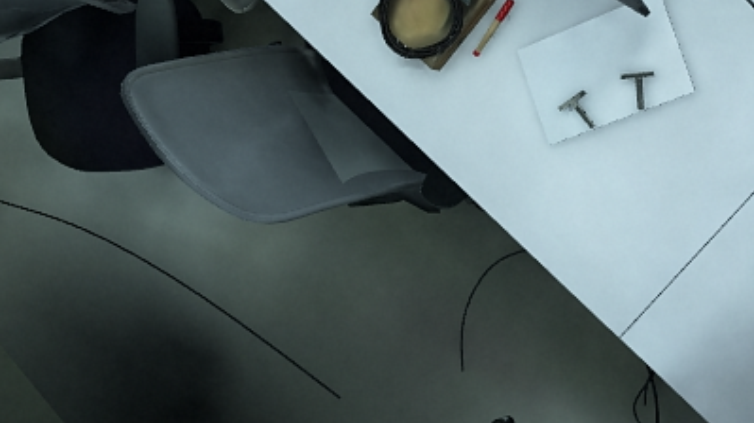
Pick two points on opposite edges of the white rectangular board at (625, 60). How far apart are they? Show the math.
Real size ~ 29.1 cm
Endpoints: (533, 94), (678, 41)
Size in pixels = sqrt((678 - 533)**2 + (94 - 41)**2) = 154 px
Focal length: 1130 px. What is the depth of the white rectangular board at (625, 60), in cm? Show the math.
Depth = focal length * real size / size in pixels = 1130 * 29.1 / 154 = 213.5 cm
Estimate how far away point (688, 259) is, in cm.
208.3
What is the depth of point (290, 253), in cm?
335.5
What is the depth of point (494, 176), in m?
2.25
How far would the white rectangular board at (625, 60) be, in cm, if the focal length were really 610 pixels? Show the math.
Depth = focal length * real size / size in pixels = 610 * 29.1 / 154 = 115.3 cm
